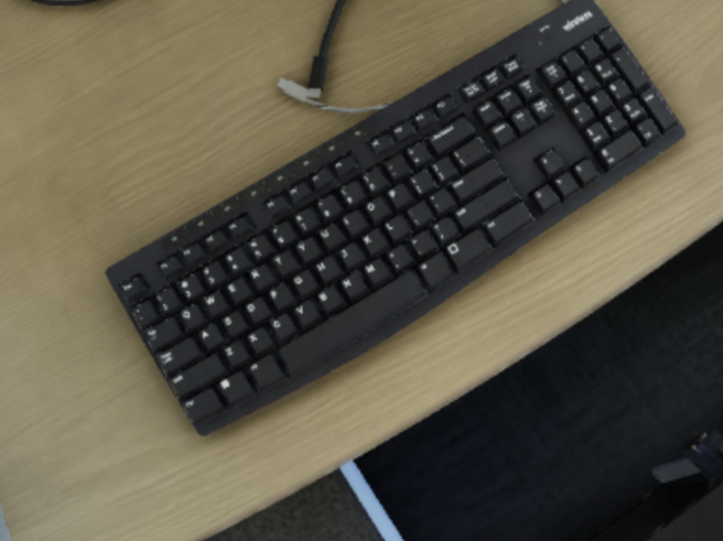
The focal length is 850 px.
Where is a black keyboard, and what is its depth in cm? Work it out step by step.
Position in the image: (496, 141)
Edges: (351, 126), (450, 298)
Span in pixels = √((450 − 351)² + (298 − 126)²) = 198 px
Physical span ≈ 14.4 cm
Distance = focal length × physical span / span in pixels = 850 × 14.4 / 198 = 61.8 cm
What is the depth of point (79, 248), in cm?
65.3
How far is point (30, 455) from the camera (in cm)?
58.9
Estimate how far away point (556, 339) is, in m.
1.287
